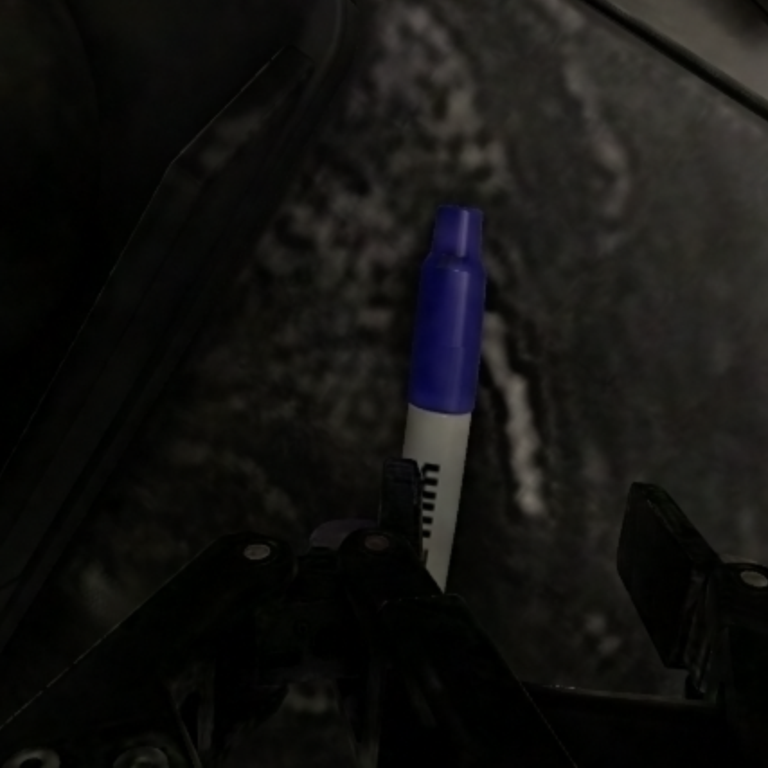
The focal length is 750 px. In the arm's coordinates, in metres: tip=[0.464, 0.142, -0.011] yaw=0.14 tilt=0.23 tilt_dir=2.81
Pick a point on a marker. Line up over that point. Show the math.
Marker: pixel (457, 335)
Where the gripper would land: (529, 436)
Offset right in the image ≈ -0.024 m
Offset up in the image ≈ 0.032 m
Image right, in the arm's axes = (cos(yaw), sin(yaw)) = (cos(0.14), sin(0.14)) = (0.990, 0.140)
Image up, in the arm's axes = (-sin(yaw), cos(yaw)) = (-0.140, 0.990)
Move = offset right · image right + offset up · image up = -0.024 · (0.990, 0.140) + 0.032 · (-0.140, 0.990) = (-0.028, 0.028) m
Goal = tip + move = (0.464, 0.142) + (-0.028, 0.028) = (0.436, 0.170) m
Distance to move = √((-0.028)² + 0.028²) = 0.040 m
Lined up before moving (within 0.02 m)? 0.040 ≥ 0.02, so no
